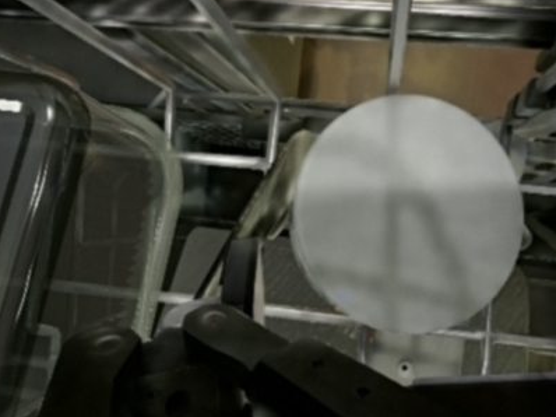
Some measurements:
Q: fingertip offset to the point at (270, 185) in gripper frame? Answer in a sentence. Your fingertips get to the point at (270, 185) if you move the hand 4.2 cm to the left, 0.6 cm up and 3.2 cm forward.
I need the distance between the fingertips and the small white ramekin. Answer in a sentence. The small white ramekin sits 2.6 cm from the gripper's fingertips.
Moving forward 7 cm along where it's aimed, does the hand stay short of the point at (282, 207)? no
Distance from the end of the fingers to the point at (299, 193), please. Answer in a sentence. Measured at the fingertips, my distance to the point at (299, 193) is 3.8 cm.
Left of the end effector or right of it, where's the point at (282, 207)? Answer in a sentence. In this image, the point at (282, 207) sits on the gripper's left.
